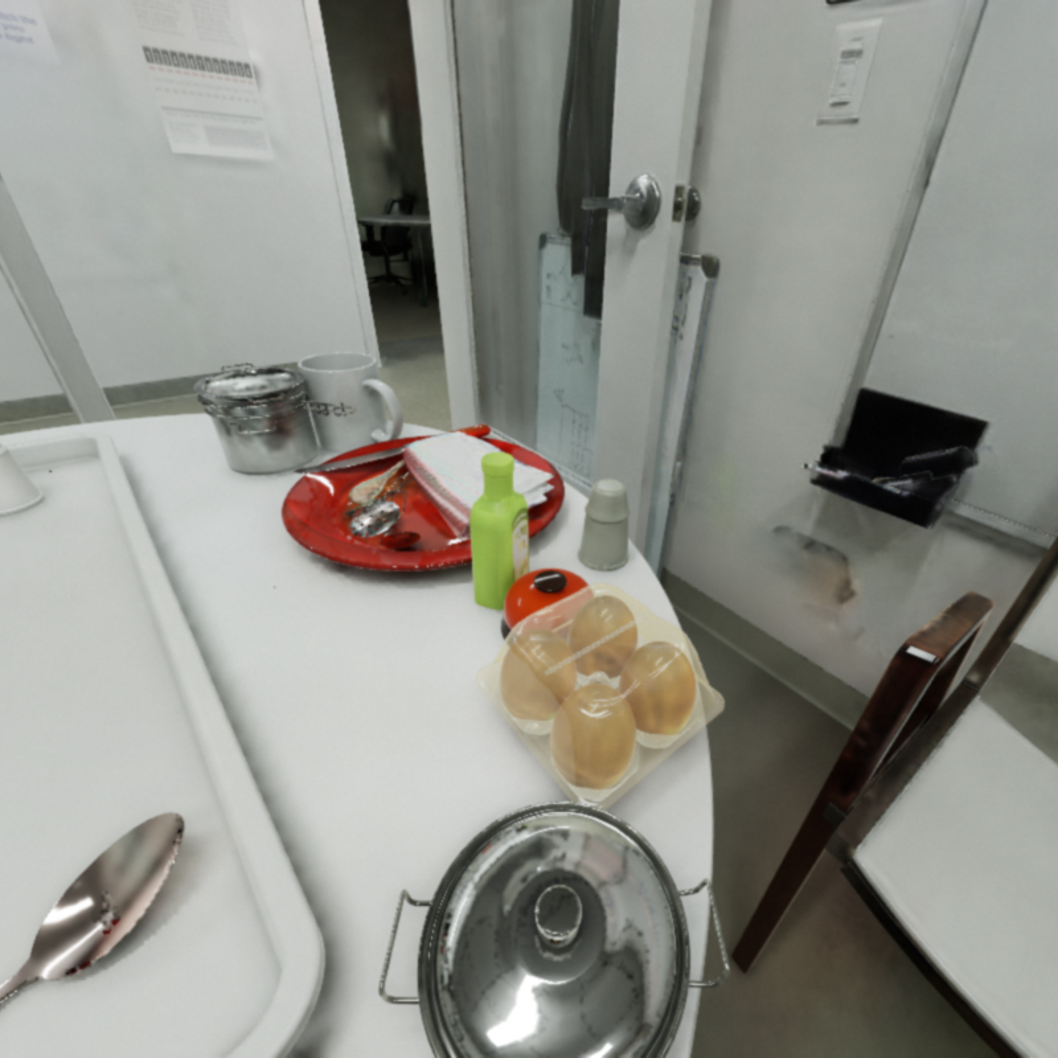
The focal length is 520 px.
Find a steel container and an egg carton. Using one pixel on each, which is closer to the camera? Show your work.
Steel container: pixel (250, 455), depth: about 53.8 cm
Egg carton: pixel (586, 698), depth: about 24.6 cm
Compare the depths: 24.6 < 53.8
Closer to the camera: egg carton
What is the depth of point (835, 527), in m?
1.075
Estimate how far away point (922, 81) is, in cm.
74.7
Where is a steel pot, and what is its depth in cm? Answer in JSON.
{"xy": [426, 926], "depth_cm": 19.3}
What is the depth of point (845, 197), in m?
0.865
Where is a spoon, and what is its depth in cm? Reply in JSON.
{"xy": [105, 886], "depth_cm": 22.2}
